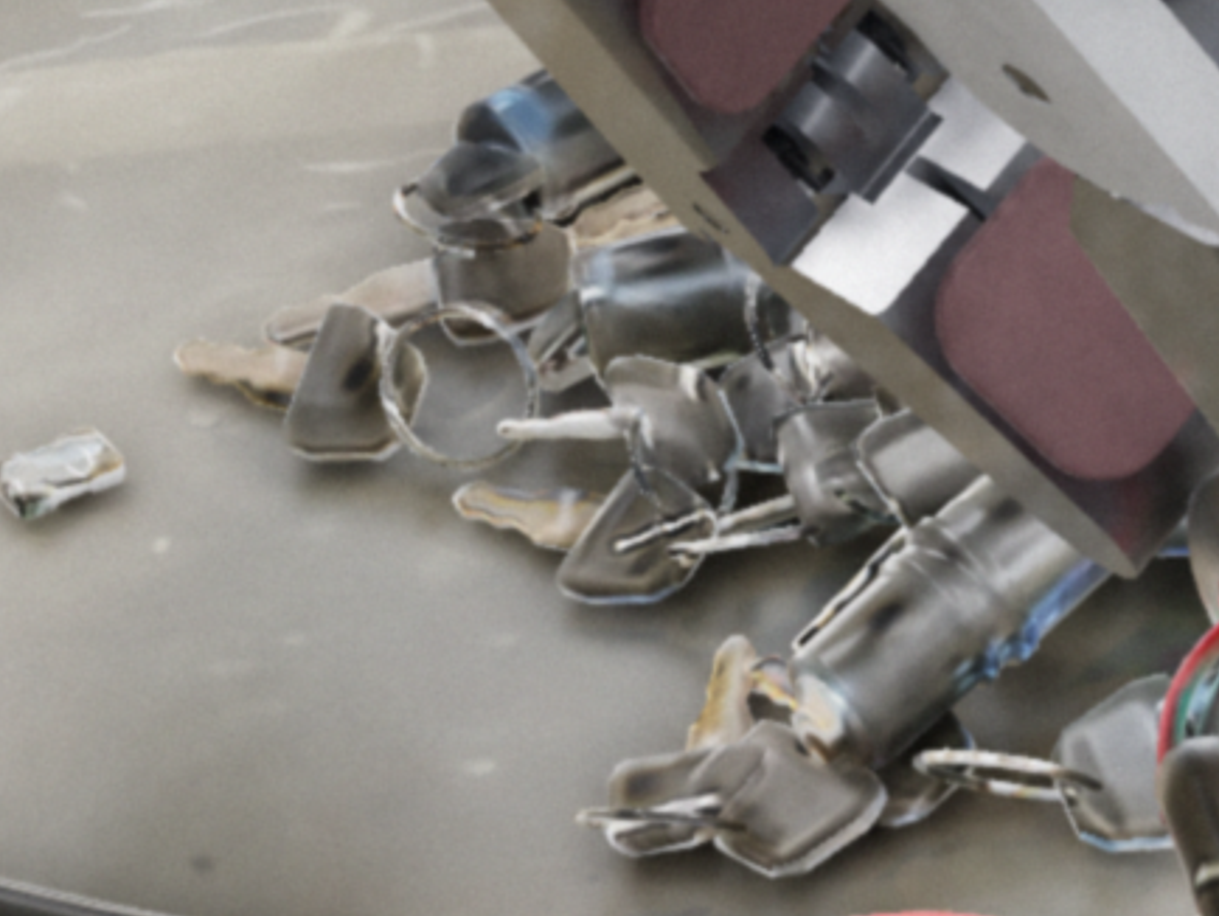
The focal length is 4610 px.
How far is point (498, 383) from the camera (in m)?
0.78
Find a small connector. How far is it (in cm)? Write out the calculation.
Location: (43, 490)
Endpoints: (0, 495), (115, 449)
Span in the image = √((115 - 0)² + (495 - 449)²) = 124 px
Physical span ≈ 2.0 cm
Distance = focal length · physical span / span in the image = 4610 · 2.0 / 124 = 74.4 cm
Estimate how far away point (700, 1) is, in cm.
45.4
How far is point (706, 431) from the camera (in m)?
0.73
